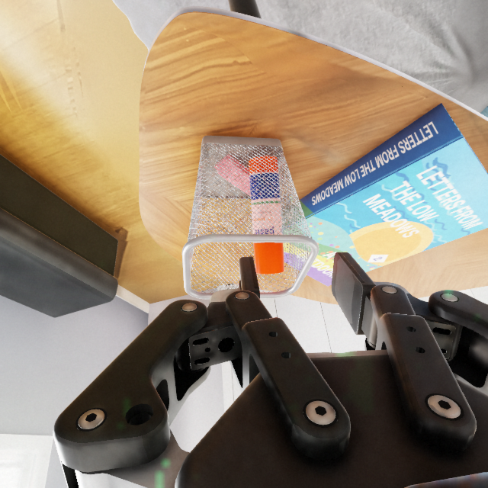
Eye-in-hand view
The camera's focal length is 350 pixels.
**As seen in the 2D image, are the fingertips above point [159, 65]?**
No.

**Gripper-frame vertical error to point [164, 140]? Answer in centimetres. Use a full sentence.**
The up/down offset of point [164, 140] from the tool axis, in the gripper frame, is 5.2 cm up.

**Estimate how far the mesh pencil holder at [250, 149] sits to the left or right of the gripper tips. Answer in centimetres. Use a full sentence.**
The left/right displacement of the mesh pencil holder at [250, 149] relative to the tool tip is 1.5 cm to the left.

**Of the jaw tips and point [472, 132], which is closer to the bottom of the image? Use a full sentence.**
The jaw tips are closer to the bottom edge than point [472, 132].

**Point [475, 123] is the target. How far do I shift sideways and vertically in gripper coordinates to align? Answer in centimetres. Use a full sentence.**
To line the gripper up with point [475, 123] in its own frame, it should move 19.5 cm to the right and 6.6 cm up.

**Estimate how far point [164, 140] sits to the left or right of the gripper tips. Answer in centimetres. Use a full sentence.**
The left/right displacement of point [164, 140] relative to the tool tip is 9.3 cm to the left.

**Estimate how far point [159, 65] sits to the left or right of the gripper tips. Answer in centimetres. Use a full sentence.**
The left/right displacement of point [159, 65] relative to the tool tip is 8.4 cm to the left.

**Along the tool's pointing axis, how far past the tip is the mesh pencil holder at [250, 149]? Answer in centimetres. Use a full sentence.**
Looking down the gripper's axis, the fingertips are behind the mesh pencil holder at [250, 149] by 16.6 cm.

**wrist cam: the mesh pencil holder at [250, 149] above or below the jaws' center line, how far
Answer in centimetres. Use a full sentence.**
The up/down move of the end effector in its own frame that lines it up with the mesh pencil holder at [250, 149] is 4.6 cm up.

